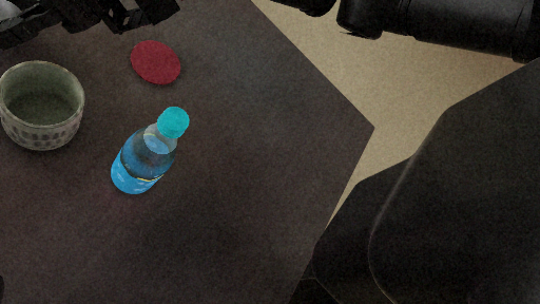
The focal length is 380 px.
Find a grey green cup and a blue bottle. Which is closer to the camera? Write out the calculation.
Grey green cup: pixel (25, 112), depth ≈ 54.4 cm
Blue bottle: pixel (151, 149), depth ≈ 45.2 cm
Comparison: 45.2 < 54.4
Answer: blue bottle
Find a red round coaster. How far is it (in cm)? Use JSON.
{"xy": [161, 69], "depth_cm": 68.3}
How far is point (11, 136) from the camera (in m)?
0.512
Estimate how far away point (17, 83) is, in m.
0.511
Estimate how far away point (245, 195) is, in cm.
69.1
